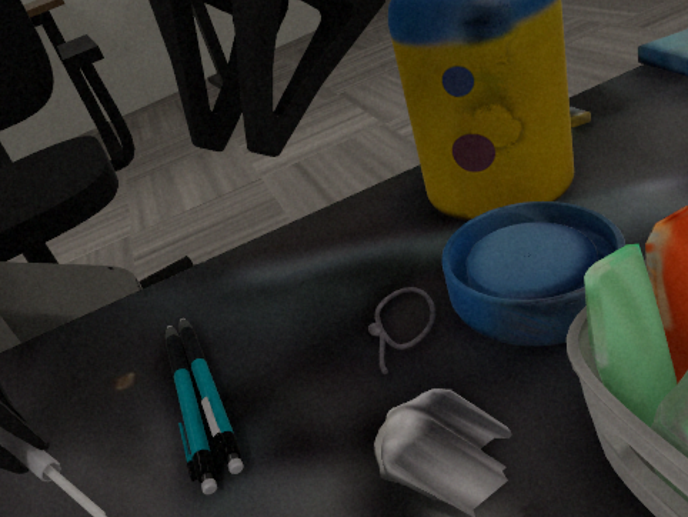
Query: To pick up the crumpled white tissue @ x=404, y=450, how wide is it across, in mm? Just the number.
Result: 52
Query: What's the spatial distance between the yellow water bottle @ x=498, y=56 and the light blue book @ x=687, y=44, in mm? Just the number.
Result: 267
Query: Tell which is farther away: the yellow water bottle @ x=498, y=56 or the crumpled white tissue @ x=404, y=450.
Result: yellow water bottle
